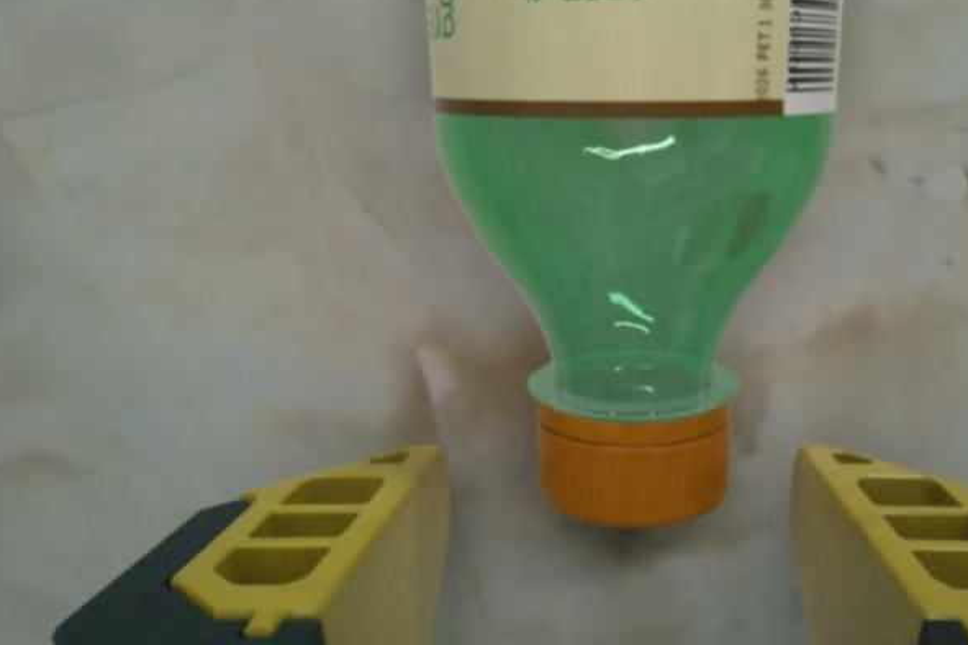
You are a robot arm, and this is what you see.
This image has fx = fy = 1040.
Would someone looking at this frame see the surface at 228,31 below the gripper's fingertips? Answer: no
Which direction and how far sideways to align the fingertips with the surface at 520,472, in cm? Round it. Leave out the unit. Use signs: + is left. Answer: +2
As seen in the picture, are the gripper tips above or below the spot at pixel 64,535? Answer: above
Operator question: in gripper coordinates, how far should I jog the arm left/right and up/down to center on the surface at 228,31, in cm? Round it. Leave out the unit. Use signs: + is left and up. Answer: (+7, +6)
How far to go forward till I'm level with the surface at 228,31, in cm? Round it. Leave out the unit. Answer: 5
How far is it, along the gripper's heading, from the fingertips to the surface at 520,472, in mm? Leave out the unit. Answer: 20
